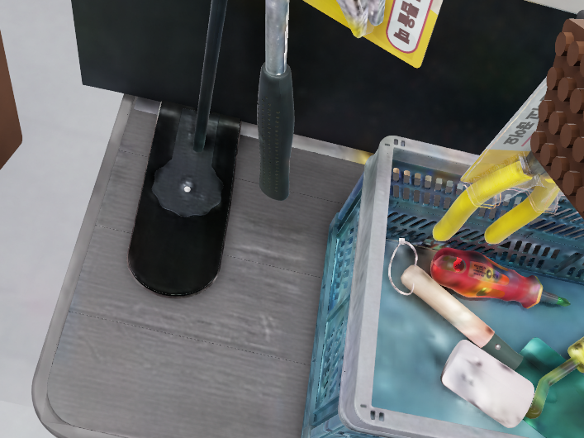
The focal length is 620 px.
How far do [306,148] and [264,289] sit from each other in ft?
0.498

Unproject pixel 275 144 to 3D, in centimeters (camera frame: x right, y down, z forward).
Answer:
(-1.0, -4.6, 38.0)

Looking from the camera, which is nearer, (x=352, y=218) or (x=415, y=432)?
(x=415, y=432)

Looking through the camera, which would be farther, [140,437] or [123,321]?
[123,321]

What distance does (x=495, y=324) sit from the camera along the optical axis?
0.562m

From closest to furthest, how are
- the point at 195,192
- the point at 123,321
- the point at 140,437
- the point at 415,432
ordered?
the point at 415,432 → the point at 140,437 → the point at 123,321 → the point at 195,192

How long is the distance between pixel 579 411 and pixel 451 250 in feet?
0.549

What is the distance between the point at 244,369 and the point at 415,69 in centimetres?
28.0

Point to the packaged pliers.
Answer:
(502,182)

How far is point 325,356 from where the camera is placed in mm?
503

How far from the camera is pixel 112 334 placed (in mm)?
496

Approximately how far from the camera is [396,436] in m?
0.385

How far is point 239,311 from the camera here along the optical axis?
0.525m

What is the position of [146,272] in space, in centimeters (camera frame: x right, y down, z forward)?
(-12.3, 4.5, 51.7)

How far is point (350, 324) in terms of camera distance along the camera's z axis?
1.337 feet

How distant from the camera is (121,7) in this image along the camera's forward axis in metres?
0.484

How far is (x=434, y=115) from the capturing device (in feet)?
1.795

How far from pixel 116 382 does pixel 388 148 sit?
275 mm
